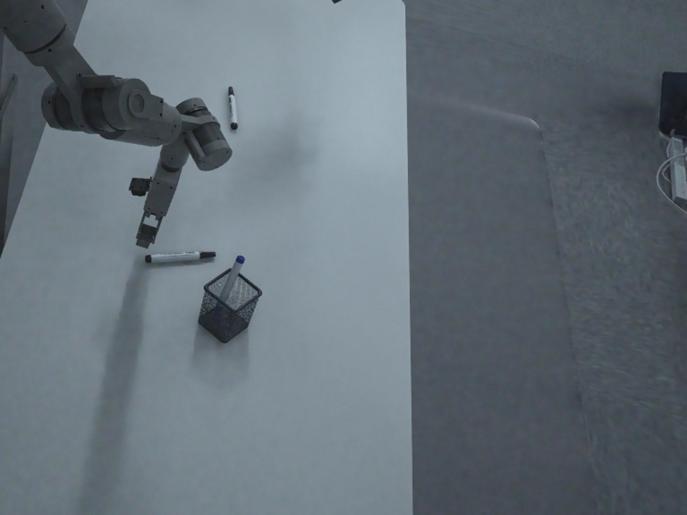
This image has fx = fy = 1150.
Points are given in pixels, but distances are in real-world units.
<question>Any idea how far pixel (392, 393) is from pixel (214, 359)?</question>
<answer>roughly 0.32 m</answer>
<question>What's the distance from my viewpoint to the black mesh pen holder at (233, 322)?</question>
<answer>roughly 2.00 m</answer>
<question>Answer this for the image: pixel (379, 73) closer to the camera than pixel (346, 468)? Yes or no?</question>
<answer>no</answer>
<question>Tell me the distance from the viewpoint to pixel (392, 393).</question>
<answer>roughly 2.07 m</answer>
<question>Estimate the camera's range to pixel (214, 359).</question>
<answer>roughly 2.01 m</answer>
